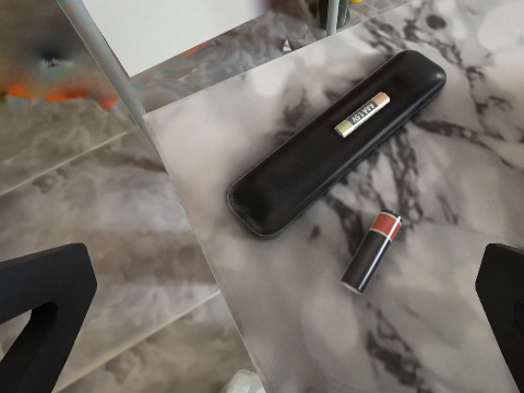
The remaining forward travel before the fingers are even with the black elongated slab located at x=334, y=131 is 136 mm.
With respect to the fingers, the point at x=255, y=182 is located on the left.
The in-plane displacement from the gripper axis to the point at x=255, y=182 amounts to 18 mm to the left and 25 mm down.
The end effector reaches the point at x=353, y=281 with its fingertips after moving 35 mm to the right, 64 mm down and 72 mm forward.
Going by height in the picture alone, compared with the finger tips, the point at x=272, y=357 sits lower.
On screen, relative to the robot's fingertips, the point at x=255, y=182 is higher.
